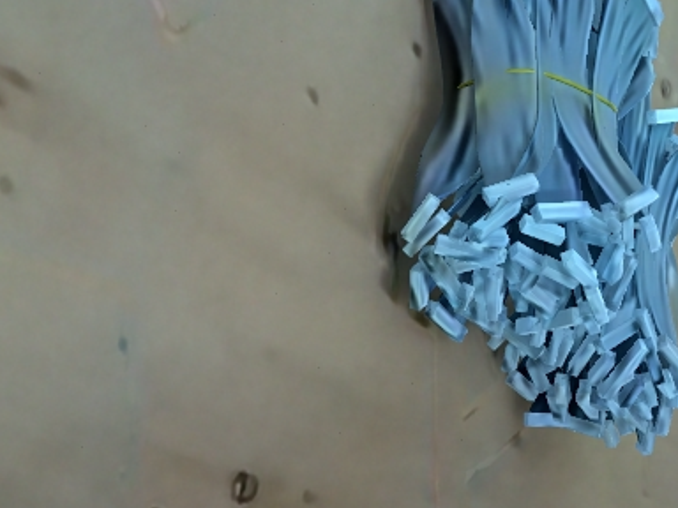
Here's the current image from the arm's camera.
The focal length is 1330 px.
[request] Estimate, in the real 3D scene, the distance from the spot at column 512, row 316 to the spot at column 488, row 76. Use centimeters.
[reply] 8.5 cm.
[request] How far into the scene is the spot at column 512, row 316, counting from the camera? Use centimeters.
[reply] 41.8 cm.
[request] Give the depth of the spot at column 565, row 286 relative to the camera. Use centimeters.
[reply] 37.5 cm.
